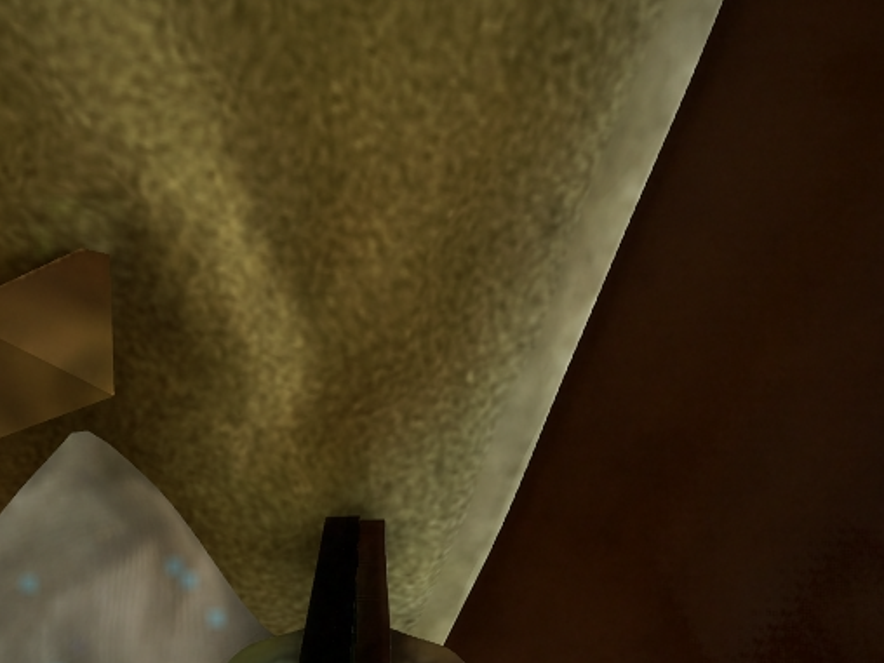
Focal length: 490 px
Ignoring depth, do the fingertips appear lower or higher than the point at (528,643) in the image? Higher.
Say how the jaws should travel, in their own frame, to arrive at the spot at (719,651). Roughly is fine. 10 cm right, 5 cm down, 2 cm forward.
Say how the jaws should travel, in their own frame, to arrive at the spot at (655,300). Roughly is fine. 6 cm right, 5 cm up, 1 cm forward.
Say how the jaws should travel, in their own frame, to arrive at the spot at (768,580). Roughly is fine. 10 cm right, 2 cm down, 2 cm forward.
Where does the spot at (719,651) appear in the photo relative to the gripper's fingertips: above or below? Below.
